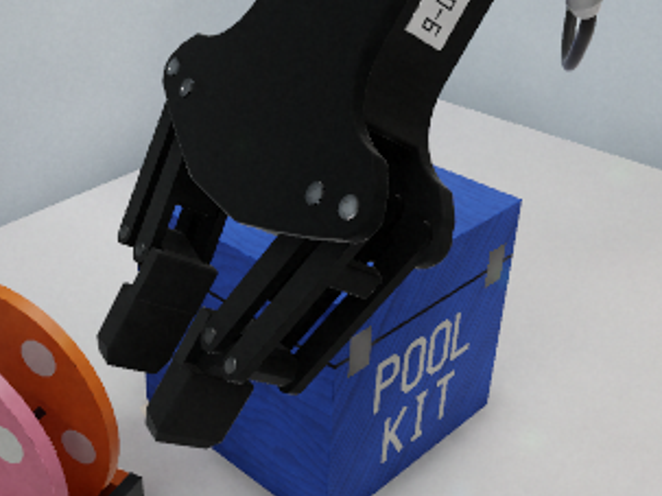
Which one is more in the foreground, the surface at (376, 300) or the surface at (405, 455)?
Pretty sure it's the surface at (376, 300).
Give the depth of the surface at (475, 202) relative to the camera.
The camera is 387 millimetres from the surface at (475, 202).
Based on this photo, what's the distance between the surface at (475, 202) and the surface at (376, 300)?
approx 214 millimetres
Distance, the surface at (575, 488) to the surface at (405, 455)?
Approximately 75 millimetres.
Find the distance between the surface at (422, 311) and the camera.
363 millimetres.
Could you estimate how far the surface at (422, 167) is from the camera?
About 183 millimetres from the camera.
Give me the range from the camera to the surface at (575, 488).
Depth: 403 millimetres.
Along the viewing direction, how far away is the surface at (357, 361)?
I'd estimate 339 millimetres.
